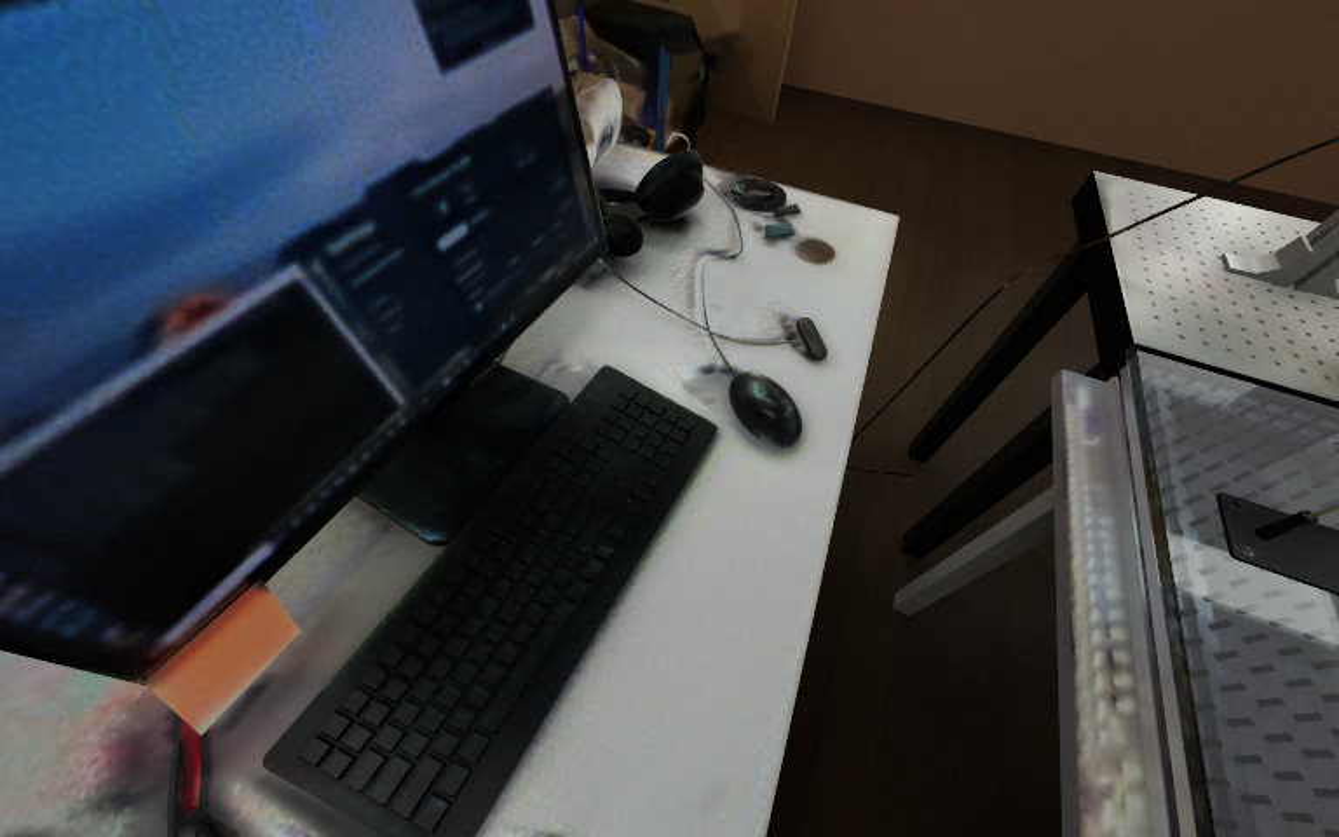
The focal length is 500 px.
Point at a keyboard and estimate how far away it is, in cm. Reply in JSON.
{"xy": [445, 705], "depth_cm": 38.8}
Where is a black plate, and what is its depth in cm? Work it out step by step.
Position in the image: (1250, 536)
Opposite edges: (1267, 571), (1288, 513)
Size in the image = √((1288 − 1267)² + (571 − 513)²) = 62 px
True size ≈ 5.4 cm
Depth = focal length × true size ÷ size in the image = 500 × 5.4 ÷ 62 = 43.5 cm
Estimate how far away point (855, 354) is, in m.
0.641
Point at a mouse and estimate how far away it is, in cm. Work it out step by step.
Position in the image: (769, 415)
Opposite edges: (734, 377), (797, 441)
Size in the image = √((797 − 734)² + (441 − 377)²) = 90 px
True size ≈ 10.2 cm
Depth = focal length × true size ÷ size in the image = 500 × 10.2 ÷ 90 = 56.7 cm
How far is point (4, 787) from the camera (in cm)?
36.2
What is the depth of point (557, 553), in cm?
46.4
